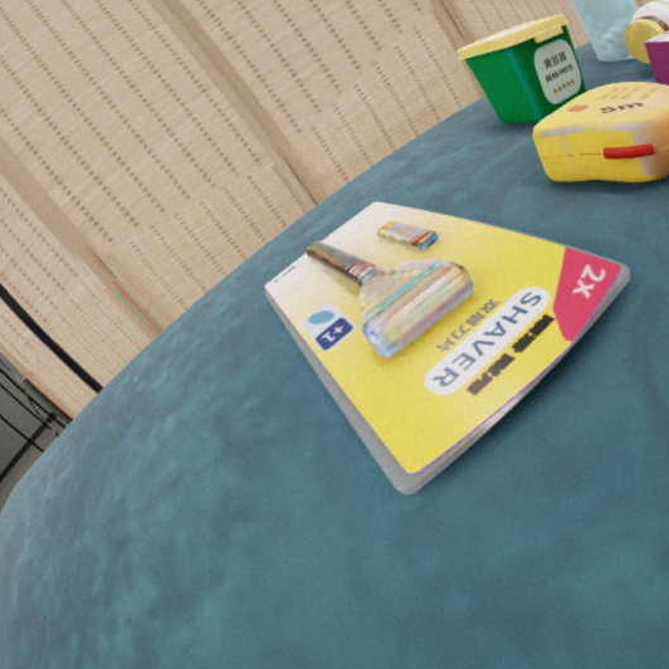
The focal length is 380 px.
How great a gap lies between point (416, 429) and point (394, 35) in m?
0.833

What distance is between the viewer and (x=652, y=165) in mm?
111

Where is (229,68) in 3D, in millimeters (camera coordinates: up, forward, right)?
(564, 655, -221)

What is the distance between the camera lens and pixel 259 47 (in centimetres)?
63.2

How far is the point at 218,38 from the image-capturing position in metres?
0.613

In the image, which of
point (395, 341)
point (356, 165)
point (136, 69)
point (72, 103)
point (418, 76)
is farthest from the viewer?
point (356, 165)

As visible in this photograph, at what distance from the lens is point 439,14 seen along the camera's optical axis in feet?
1.901

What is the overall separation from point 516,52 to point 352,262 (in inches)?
7.76

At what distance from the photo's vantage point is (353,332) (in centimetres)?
15.0

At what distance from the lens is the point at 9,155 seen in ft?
1.527

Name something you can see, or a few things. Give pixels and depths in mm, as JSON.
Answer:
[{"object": "razor pack", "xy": [413, 364], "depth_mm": 119}, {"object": "yellow tape measure", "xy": [659, 126], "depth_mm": 99}, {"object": "light blue pitcher", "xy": [602, 6], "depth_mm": 211}]

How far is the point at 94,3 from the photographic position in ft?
1.527

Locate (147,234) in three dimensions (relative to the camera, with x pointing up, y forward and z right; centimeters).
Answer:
(19.4, 66.1, -35.9)

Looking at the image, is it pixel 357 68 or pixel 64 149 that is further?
pixel 357 68

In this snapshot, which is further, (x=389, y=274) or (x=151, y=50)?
(x=151, y=50)

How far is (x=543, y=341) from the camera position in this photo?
0.095m

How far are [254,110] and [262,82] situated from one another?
2.54 inches

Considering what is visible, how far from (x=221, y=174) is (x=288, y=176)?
0.501 ft
